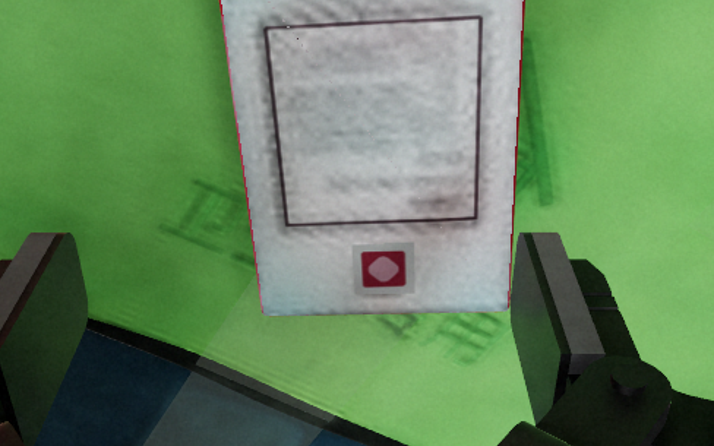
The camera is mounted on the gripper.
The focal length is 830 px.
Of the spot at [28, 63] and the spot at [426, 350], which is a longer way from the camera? The spot at [426, 350]
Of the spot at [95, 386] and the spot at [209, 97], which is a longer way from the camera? The spot at [95, 386]
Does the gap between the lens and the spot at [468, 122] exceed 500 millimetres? No
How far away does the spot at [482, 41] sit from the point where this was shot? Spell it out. One hundred eighty-six millimetres
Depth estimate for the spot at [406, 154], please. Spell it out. Two hundred millimetres
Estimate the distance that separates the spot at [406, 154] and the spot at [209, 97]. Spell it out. Sixty-five millimetres
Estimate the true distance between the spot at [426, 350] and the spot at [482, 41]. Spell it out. One hundred twenty-six millimetres
